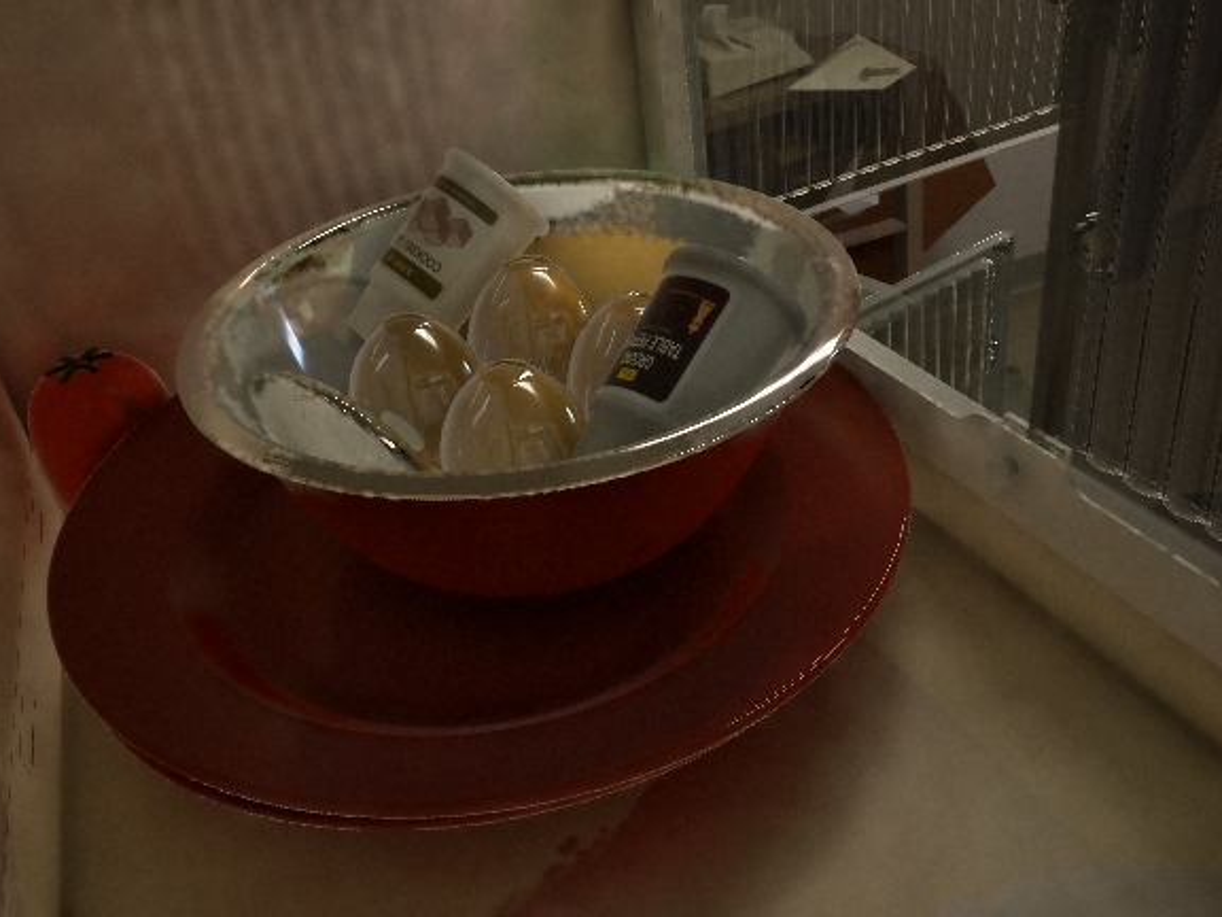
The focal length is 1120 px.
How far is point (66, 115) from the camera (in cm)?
40.2
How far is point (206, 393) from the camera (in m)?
0.31
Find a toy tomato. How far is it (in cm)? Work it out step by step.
Pixel: (75, 421)
Edges: (38, 461), (132, 356)
Span in the image = sqrt((132 - 38)^2 + (461 - 356)^2) = 141 px
Actual span: about 5.1 cm
Depth = focal length * actual span / span in the image = 1120 * 5.1 / 141 = 40.5 cm
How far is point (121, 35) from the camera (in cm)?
39.4
